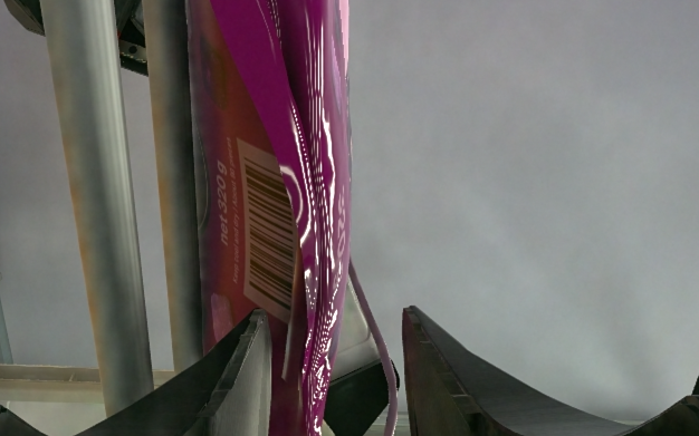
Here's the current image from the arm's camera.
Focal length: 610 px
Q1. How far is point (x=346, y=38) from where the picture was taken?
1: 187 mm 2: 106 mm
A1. 1

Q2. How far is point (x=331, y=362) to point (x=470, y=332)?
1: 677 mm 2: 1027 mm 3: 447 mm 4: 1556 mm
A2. 1

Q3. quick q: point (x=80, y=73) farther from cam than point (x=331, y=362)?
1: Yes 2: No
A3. 2

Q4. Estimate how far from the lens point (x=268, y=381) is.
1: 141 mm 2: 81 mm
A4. 1

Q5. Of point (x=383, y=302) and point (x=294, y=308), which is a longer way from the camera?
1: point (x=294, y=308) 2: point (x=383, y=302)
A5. 2

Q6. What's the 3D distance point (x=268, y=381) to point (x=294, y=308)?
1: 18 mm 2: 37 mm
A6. 1

